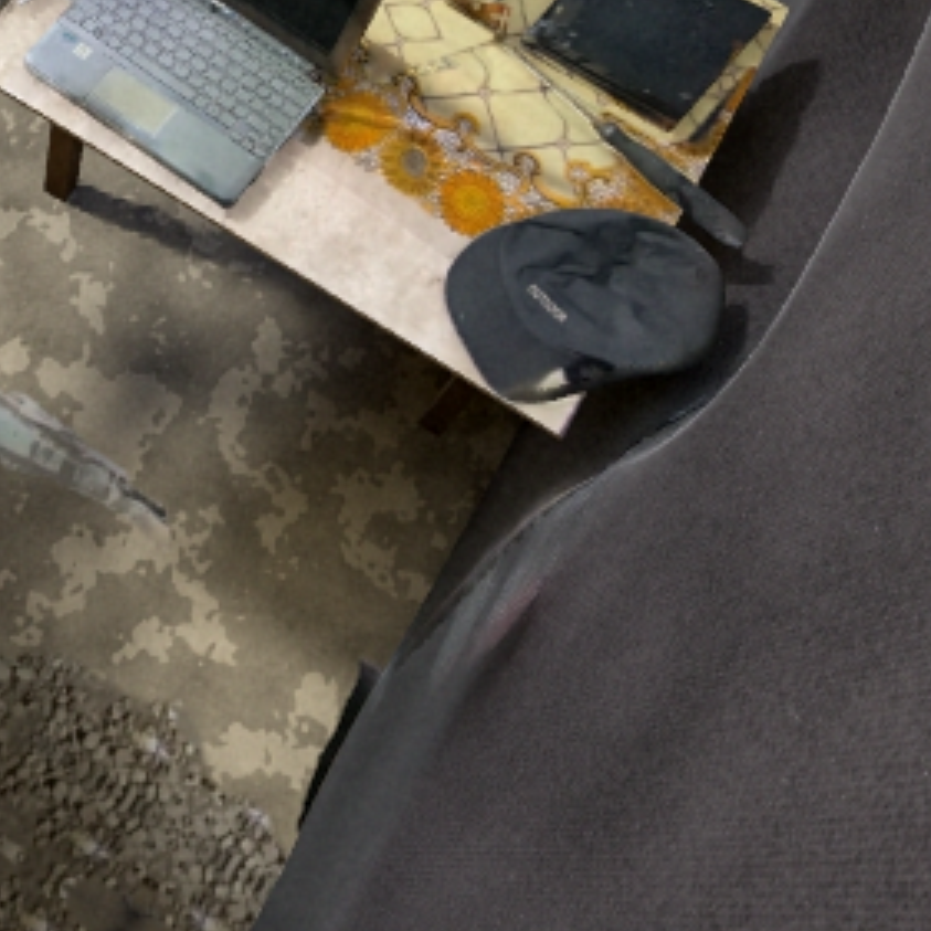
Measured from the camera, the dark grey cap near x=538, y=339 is 1.56 m away.
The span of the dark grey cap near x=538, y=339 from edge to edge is 0.19 m.
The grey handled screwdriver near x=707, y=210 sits 1.66 m from the camera.
